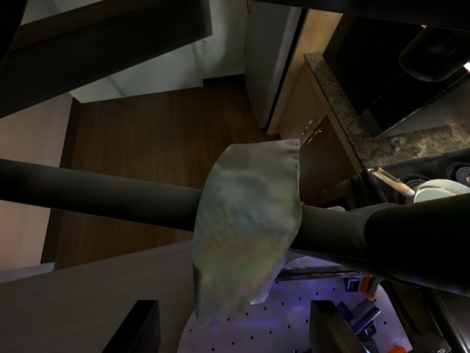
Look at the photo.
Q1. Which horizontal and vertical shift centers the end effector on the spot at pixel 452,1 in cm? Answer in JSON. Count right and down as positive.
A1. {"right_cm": 9.1, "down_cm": -13.0}

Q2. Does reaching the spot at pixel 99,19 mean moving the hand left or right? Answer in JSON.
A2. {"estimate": "left"}

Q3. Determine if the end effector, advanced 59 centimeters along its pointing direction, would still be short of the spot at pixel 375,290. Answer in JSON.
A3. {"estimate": false}

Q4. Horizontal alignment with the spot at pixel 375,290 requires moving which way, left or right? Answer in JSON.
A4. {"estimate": "right"}

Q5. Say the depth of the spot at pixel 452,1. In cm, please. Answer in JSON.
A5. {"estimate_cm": 6.5}

